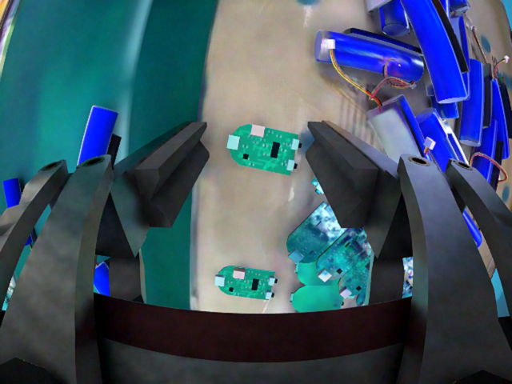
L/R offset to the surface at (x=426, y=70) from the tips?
11cm to the right
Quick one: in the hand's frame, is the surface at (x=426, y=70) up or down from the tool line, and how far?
5cm up
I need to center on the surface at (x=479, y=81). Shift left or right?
right
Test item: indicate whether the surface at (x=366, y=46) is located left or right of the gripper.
right
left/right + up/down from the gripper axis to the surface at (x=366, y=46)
6cm to the right and 5cm up
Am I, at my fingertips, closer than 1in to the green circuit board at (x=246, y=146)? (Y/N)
Y
